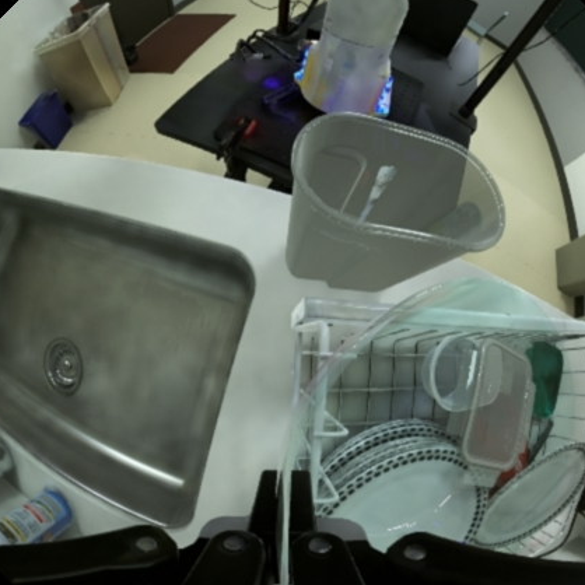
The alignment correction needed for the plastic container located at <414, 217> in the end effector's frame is 13.4 cm to the right and 18.3 cm up.
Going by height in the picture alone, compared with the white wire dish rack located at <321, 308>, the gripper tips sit lower.
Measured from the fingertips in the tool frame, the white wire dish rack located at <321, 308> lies 2.1 cm to the right, 7.6 cm up and 11.8 cm forward.
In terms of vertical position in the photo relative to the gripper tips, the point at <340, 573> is further down.
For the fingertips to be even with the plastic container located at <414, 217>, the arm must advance 18.4 cm.
